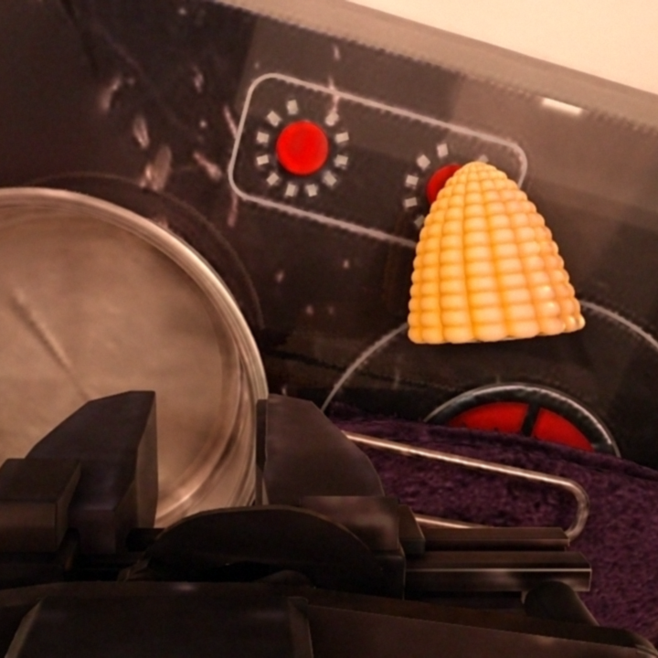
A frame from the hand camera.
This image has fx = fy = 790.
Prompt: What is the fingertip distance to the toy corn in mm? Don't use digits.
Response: Sixty-eight millimetres

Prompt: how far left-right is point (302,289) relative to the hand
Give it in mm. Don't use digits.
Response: Right by twenty-two millimetres

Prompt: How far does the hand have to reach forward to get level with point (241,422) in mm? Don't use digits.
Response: Fifty-two millimetres

